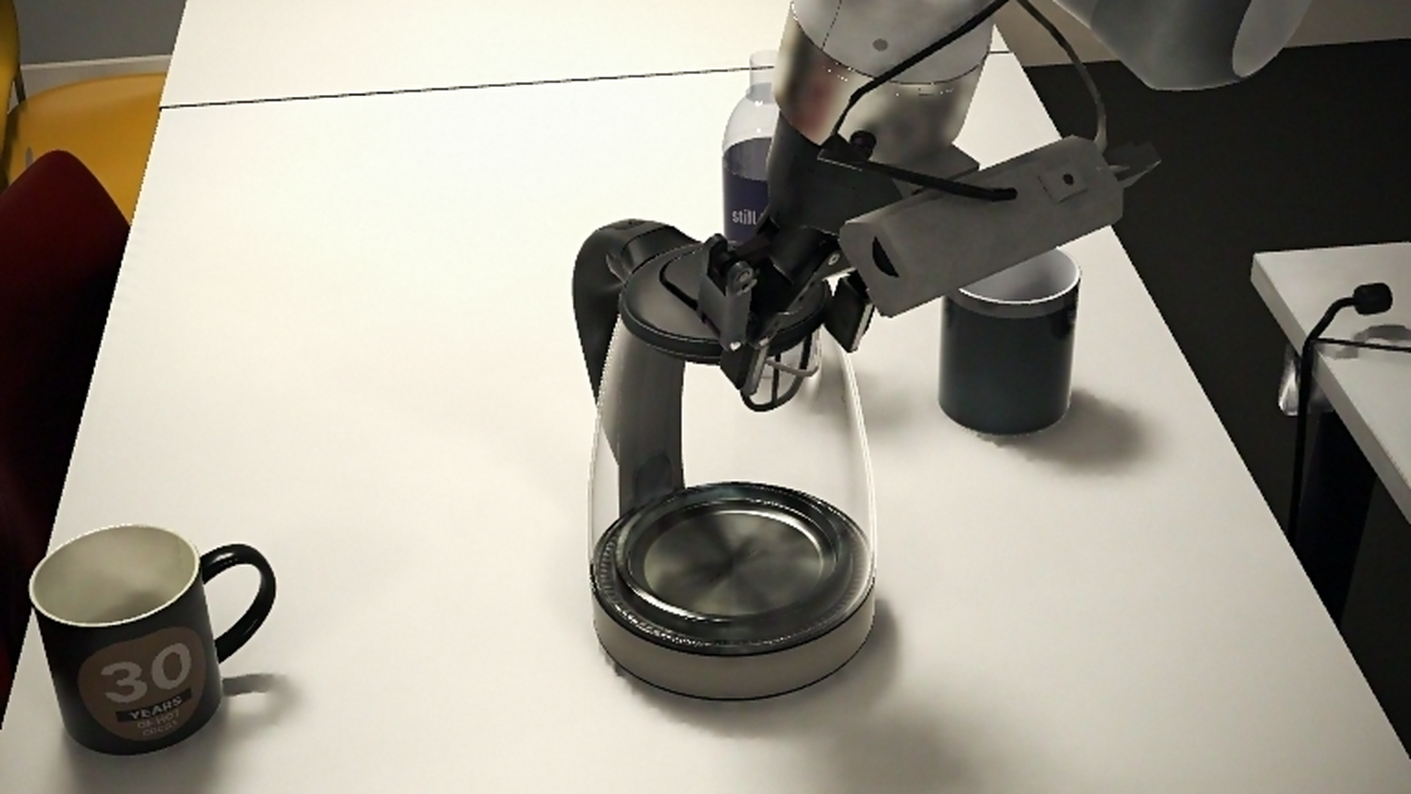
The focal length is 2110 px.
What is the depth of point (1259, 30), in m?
0.850
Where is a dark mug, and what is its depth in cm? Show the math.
Pixel: (146, 658)
Edges: (47, 661), (273, 601)
Size in pixels = sqrt((273 - 47)^2 + (661 - 601)^2) = 234 px
Physical size ≈ 12.5 cm
Distance = focal length * physical size / size in pixels = 2110 * 12.5 / 234 = 112.7 cm
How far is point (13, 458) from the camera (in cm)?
160.5
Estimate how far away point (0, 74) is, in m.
2.453
